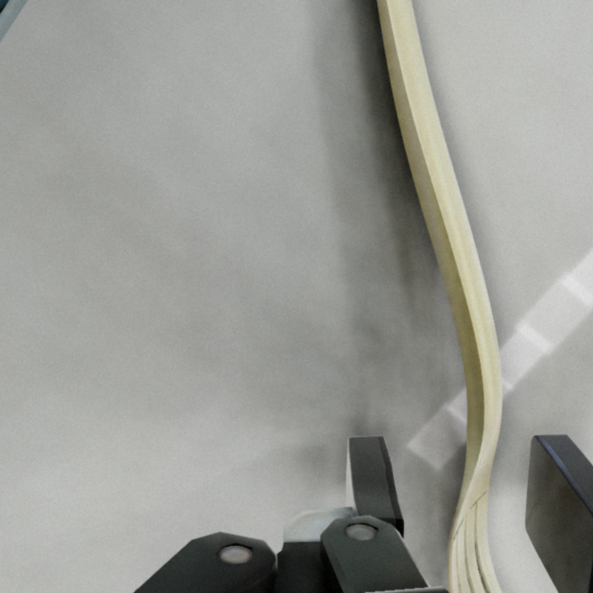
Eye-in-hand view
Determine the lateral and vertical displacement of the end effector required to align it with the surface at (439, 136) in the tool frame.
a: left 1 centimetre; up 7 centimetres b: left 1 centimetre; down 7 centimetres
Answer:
a
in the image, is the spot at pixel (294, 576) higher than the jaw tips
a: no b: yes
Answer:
a
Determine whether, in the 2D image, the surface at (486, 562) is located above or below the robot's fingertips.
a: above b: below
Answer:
b
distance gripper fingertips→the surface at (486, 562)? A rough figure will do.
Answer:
3 centimetres.
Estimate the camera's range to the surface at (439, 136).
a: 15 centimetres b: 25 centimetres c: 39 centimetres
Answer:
a
